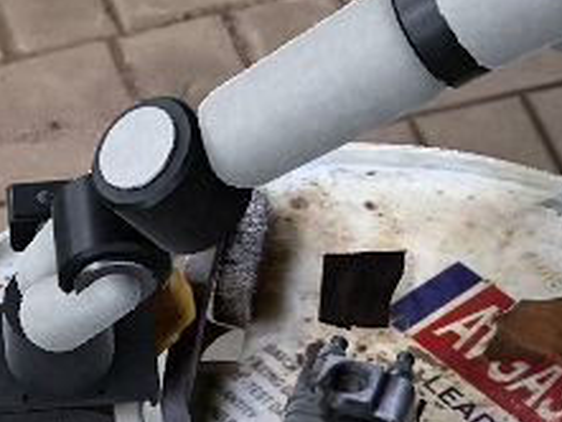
In this picture, how far from the camera is the surface at x=77, y=420?
=> ~2.11 m
In this picture, how far from the camera is the surface at x=179, y=400?
=> ~2.19 m
In this picture, how far from the camera is the surface at x=176, y=143?
=> ~1.96 m
